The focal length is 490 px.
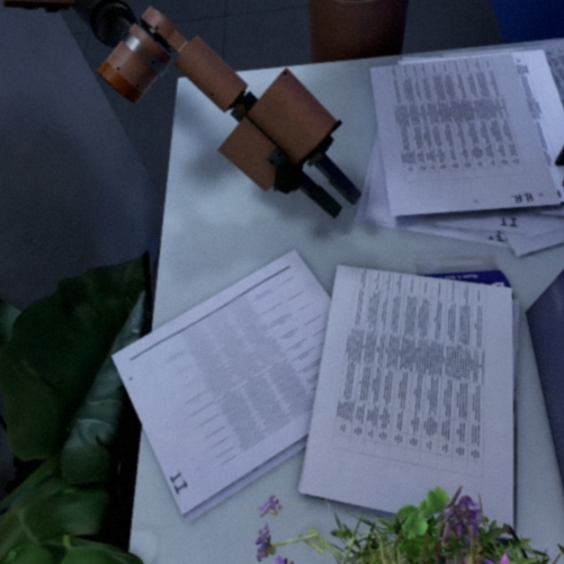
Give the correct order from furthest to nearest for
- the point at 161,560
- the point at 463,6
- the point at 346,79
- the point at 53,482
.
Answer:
the point at 463,6 > the point at 346,79 > the point at 53,482 > the point at 161,560

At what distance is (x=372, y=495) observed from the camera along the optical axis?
525mm

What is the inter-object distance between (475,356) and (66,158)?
3.039ft

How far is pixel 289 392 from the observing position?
23.18 inches

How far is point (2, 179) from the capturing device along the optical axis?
2.928 ft

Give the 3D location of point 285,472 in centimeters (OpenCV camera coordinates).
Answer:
(0.4, 21.4, 55.6)

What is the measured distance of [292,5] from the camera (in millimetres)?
2059

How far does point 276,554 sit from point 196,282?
34.4 centimetres

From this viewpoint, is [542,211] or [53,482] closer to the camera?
[53,482]

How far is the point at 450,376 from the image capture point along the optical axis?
22.41 inches

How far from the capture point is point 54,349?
61.2 cm

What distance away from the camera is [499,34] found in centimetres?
185.9

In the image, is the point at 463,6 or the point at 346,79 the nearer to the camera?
the point at 346,79

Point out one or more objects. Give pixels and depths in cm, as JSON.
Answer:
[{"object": "white sheet", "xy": [547, 131], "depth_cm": 69.8}]

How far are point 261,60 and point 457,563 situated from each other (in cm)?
193.5

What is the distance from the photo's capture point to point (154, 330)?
64.2 centimetres

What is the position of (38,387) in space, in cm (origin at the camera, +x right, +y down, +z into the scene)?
(-28.3, 12.3, 56.8)

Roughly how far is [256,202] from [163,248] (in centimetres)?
15.0
